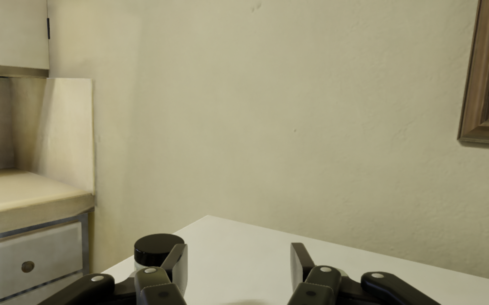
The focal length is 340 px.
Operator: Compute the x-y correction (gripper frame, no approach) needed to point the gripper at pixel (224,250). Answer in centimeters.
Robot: You'd move 2.6 centimeters to the left and 9.9 centimeters down.
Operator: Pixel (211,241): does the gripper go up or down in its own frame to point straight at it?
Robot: It's down in the gripper's frame.
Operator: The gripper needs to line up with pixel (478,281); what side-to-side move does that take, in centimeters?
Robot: 29.9 centimeters to the right, approximately.
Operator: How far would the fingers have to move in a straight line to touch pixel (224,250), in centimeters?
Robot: 31.5 centimeters.
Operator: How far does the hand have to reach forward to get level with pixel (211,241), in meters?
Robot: Approximately 0.326 meters.
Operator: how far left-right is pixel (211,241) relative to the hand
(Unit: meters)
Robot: For pixel (211,241): 0.047 meters to the left.
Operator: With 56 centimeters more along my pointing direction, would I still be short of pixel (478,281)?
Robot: No.
